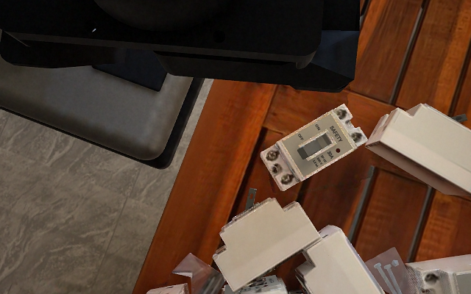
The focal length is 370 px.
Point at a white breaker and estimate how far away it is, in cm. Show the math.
Location: (447, 163)
Edges: (414, 176), (449, 116)
Apparent span = sqrt((449 - 414)**2 + (176 - 116)**2) = 69 px
Physical span ~ 5.6 cm
Distance = focal length * physical span / apparent span = 370 * 5.6 / 69 = 30.0 cm
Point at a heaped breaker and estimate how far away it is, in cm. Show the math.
Location: (279, 228)
Edges: (214, 259), (300, 204)
Apparent span = sqrt((300 - 214)**2 + (259 - 204)**2) = 102 px
Physical span ~ 7.9 cm
Distance = focal length * physical span / apparent span = 370 * 7.9 / 102 = 28.7 cm
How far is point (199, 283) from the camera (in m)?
0.31
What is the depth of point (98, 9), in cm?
11.6
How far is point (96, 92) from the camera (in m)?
0.75
